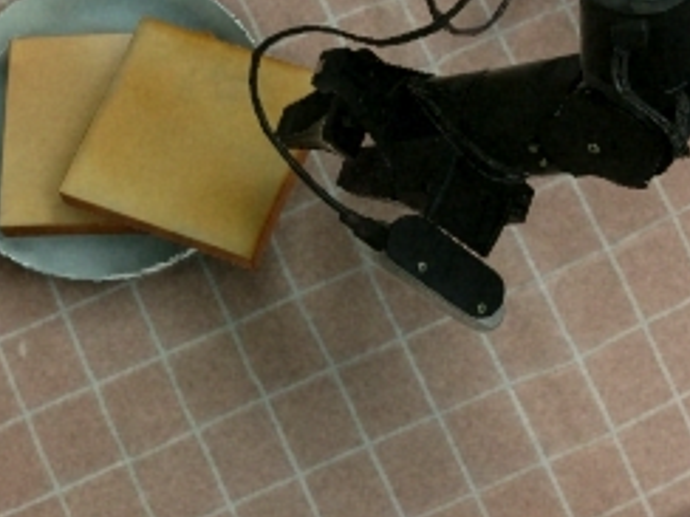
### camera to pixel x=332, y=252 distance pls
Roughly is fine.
about 7 ft

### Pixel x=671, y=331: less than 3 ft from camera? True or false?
false

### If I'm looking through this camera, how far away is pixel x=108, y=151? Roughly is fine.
about 7 ft

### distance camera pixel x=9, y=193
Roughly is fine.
about 7 ft

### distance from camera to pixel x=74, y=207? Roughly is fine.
about 7 ft

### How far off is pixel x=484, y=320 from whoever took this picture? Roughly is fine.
about 6 ft

